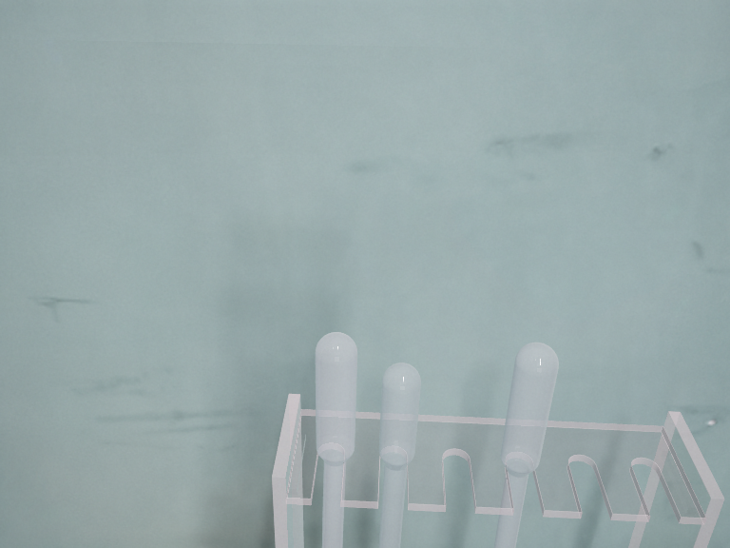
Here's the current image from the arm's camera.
### Need depth of the tall clear rack at 690,519 from the camera.
A) 25.0 cm
B) 12.6 cm
A)

### What's the depth to the long plastic dropper at 331,445?
A) 54.6 cm
B) 26.1 cm
B)

### How much distance separates the camera from the surface at 569,163?
A) 26.6 cm
B) 13.6 cm
C) 7.0 cm
A)

### depth from camera for the short plastic dropper at 400,419
A) 12.2 cm
B) 25.3 cm
B)

